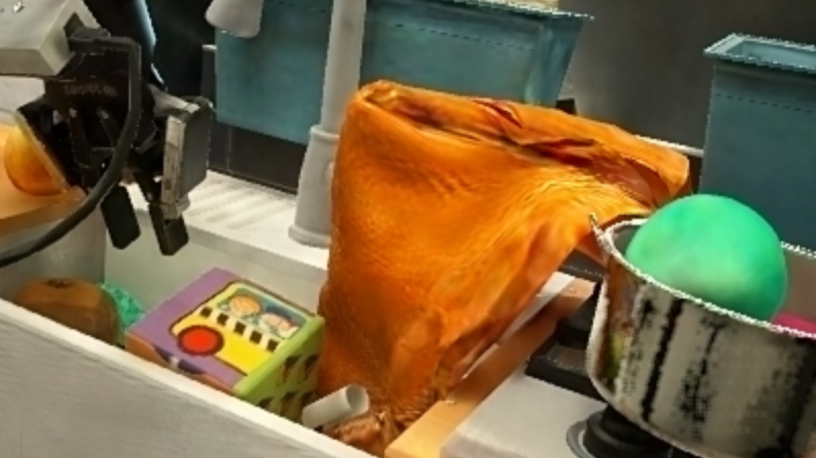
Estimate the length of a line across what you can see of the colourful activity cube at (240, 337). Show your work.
Actual size ≈ 9.4 cm
Endpoints: (161, 304), (318, 371)
Size in the image = √((318 − 161)² + (371 − 304)²) = 171 px
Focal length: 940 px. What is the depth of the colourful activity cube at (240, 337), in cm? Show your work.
Depth = focal length × actual size ÷ size in the image = 940 × 9.4 ÷ 171 = 51.7 cm
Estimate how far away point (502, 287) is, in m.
0.425
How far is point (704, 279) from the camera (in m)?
0.345
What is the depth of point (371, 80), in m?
0.637
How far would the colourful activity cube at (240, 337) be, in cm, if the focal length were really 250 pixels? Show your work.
Depth = focal length × actual size ÷ size in the image = 250 × 9.4 ÷ 171 = 13.7 cm
